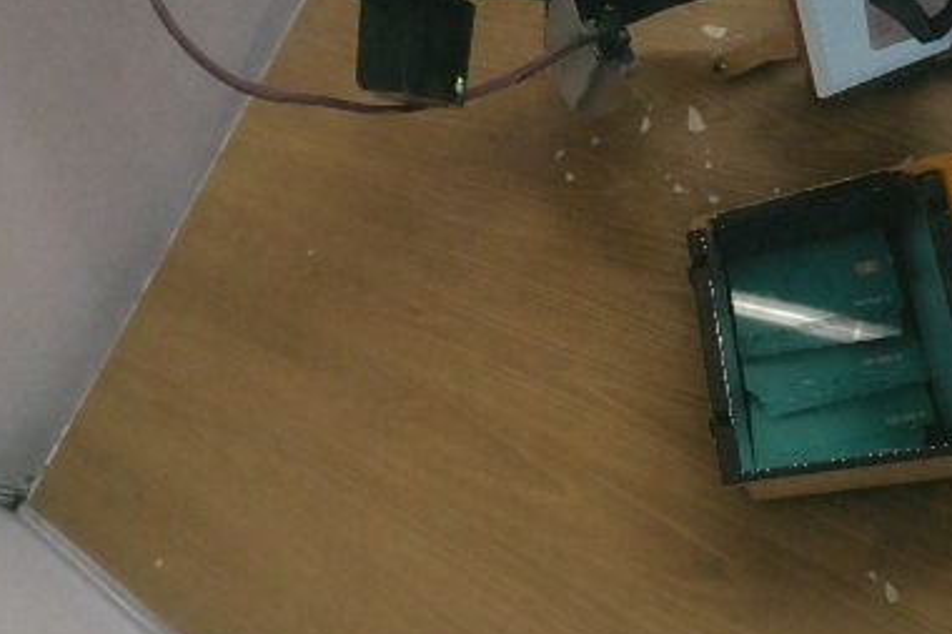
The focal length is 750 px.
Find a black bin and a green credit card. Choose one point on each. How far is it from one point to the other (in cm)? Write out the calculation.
Black bin: pixel (938, 314), depth ≈ 36.7 cm
Green credit card: pixel (825, 279), depth ≈ 43.3 cm
Gap across the image ≈ 4.0 cm
Depth gap = 43.3 − 36.7 = 6.6 cm
Total distance = √(gap across the image² + depth gap²) = √(4.0² + 6.6²) = 7.7 cm
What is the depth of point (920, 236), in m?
0.376
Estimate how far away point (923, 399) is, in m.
0.403
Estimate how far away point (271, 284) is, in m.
0.633
